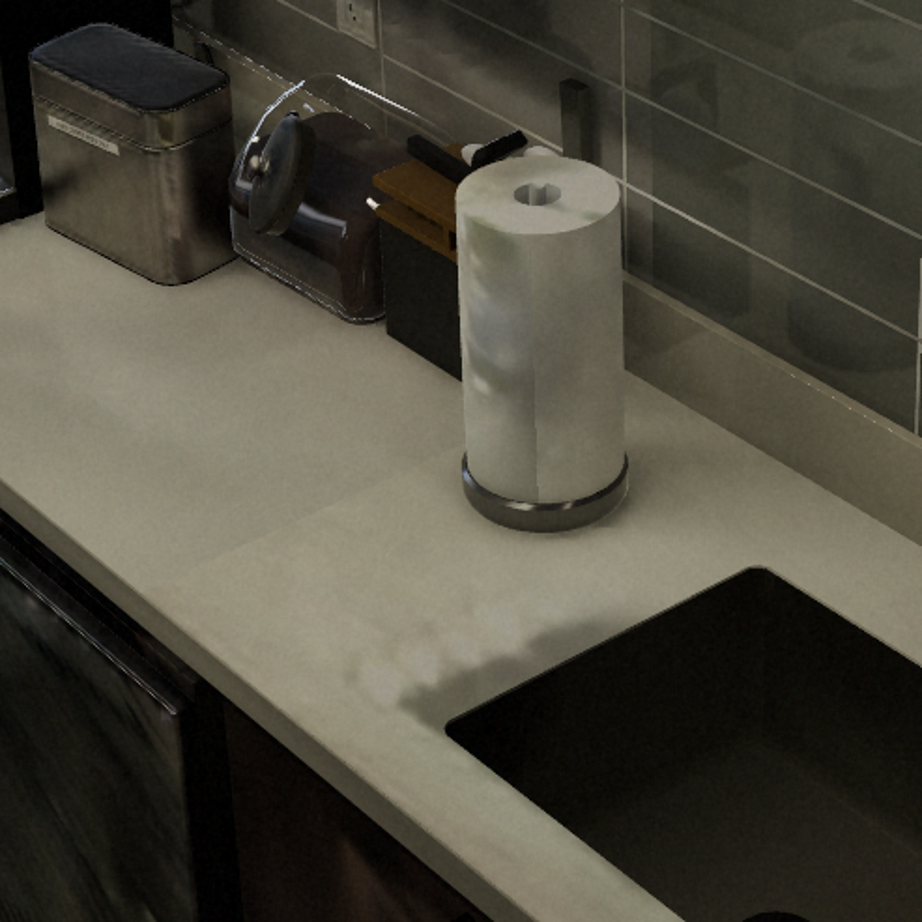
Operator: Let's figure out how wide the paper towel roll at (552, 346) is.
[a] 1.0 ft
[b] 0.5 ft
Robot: b
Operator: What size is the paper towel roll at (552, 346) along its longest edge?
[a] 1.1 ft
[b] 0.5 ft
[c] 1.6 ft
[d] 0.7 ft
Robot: a
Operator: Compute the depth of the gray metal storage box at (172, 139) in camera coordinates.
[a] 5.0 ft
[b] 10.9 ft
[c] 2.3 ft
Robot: b
